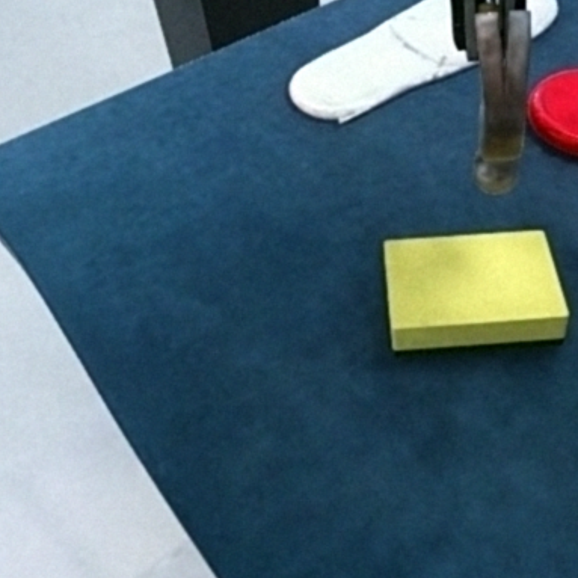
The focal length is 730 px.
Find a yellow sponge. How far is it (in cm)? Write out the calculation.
Pixel: (445, 273)
Edge pixels: (388, 299), (559, 287)
Apparent size = √((559 - 388)² + (299 - 287)²) = 171 px
True size ≈ 9.7 cm
Distance = focal length · true size / apparent size = 730 · 9.7 / 171 = 41.4 cm
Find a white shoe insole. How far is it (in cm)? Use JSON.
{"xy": [373, 80], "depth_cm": 58.5}
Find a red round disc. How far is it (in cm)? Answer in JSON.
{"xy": [571, 119], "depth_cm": 53.4}
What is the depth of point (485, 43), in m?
0.33
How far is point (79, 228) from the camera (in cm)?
48.9
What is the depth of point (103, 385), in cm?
40.6
